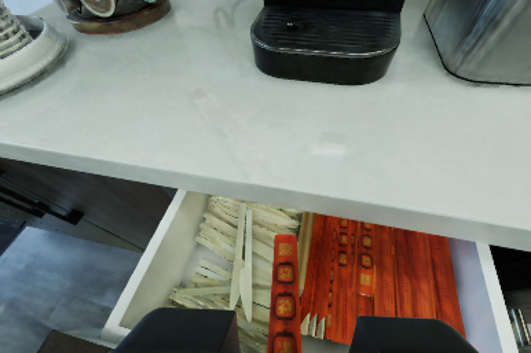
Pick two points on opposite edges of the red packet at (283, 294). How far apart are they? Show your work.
Physical span ~ 2.3 cm
Edge pixels: (271, 294), (299, 294)
Span in pixels = 299 - 271 = 28 px
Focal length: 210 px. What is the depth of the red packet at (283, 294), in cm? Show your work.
Distance from the camera = focal length * physical span / span in pixels = 210 * 2.3 / 28 = 17.2 cm
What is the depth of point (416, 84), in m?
0.28
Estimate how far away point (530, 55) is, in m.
0.24
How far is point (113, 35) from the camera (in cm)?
39.6
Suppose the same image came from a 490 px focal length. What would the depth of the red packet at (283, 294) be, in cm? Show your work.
Distance from the camera = focal length * physical span / span in pixels = 490 * 2.3 / 28 = 40.2 cm
